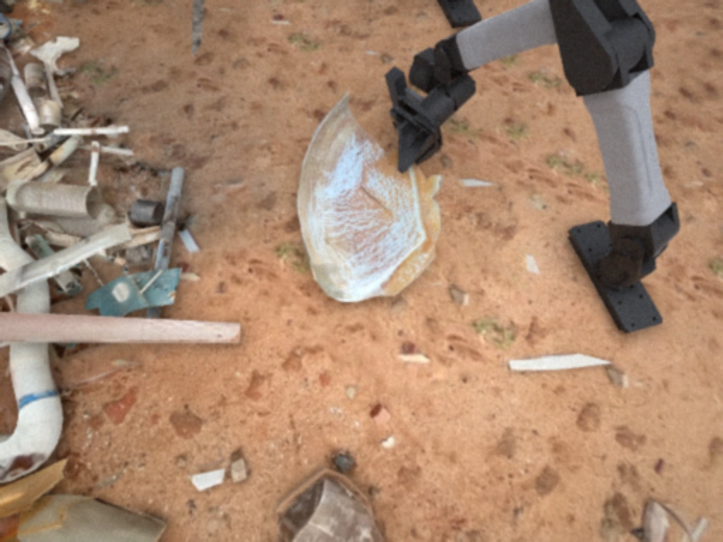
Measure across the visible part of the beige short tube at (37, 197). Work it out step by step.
Actual size ≈ 12.4 cm
Edge pixels: (7, 194), (85, 202)
Apparent size = √((85 - 7)² + (202 - 194)²) = 78 px
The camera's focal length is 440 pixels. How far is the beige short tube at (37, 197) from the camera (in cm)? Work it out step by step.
Depth = focal length · actual size / apparent size = 440 · 12.4 / 78 = 69.9 cm
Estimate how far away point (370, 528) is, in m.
0.54
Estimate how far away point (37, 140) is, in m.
0.77
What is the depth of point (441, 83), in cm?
76.9
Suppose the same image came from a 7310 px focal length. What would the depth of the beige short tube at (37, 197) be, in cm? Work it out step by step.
Depth = focal length · actual size / apparent size = 7310 · 12.4 / 78 = 1162.1 cm
